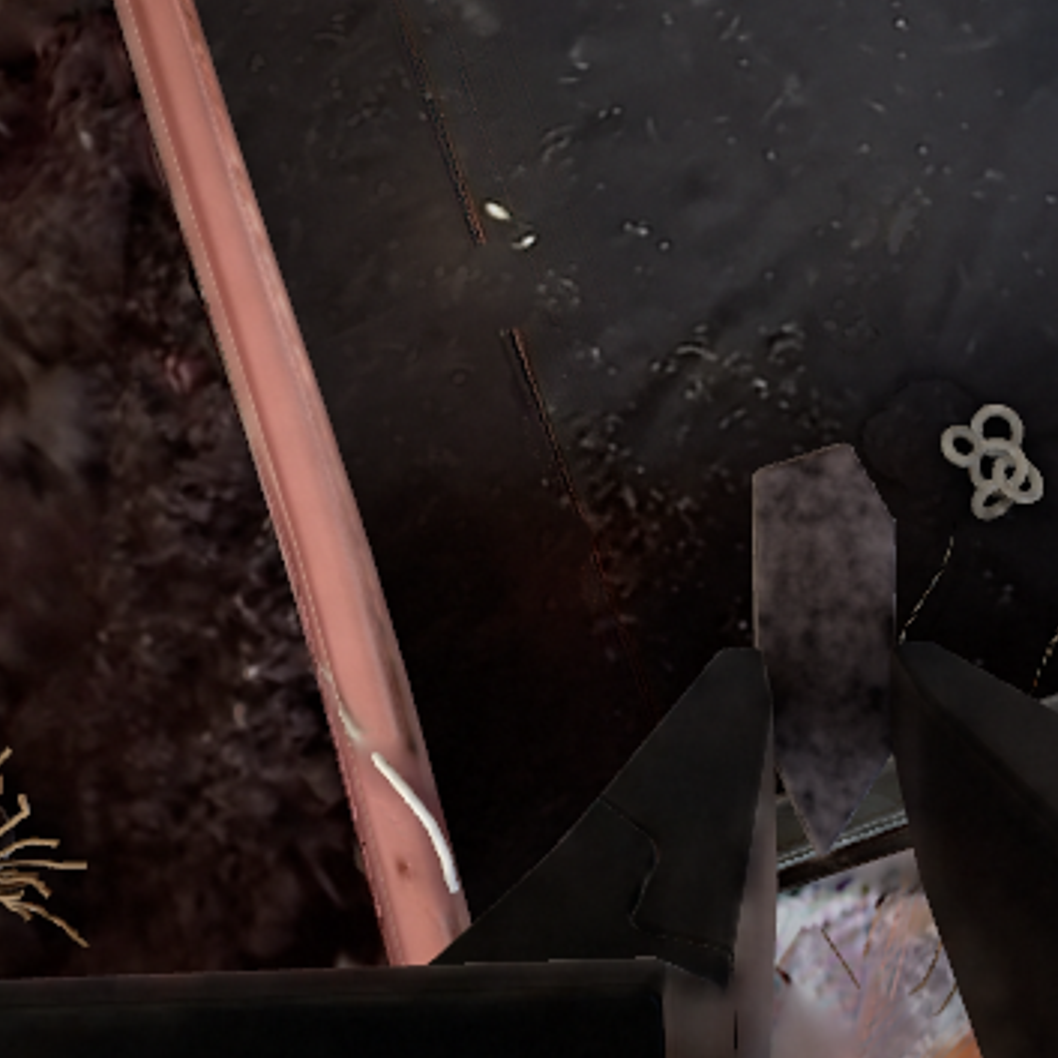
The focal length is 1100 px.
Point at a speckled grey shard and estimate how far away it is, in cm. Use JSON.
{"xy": [819, 529], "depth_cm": 10.9}
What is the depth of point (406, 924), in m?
0.188
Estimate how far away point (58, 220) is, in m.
0.266
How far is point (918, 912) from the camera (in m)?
0.319
